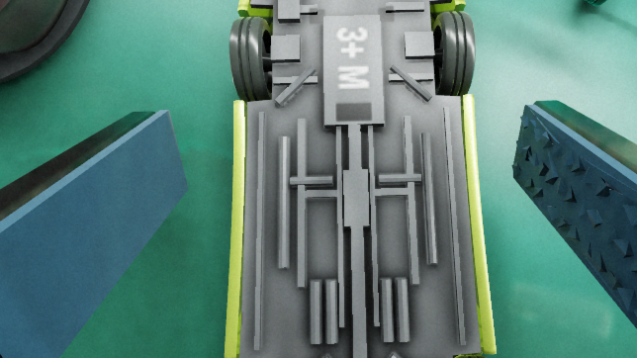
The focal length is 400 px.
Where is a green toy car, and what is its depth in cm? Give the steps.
Position in the image: (374, 181)
Opposite edges: (232, 198), (480, 198)
Size in pixels = 480 - 232 = 248 px
True size: about 5.3 cm
Depth = focal length * true size / size in pixels = 400 * 5.3 / 248 = 8.5 cm
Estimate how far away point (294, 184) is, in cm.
8.6
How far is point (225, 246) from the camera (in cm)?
12.2
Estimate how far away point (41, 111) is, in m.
0.129
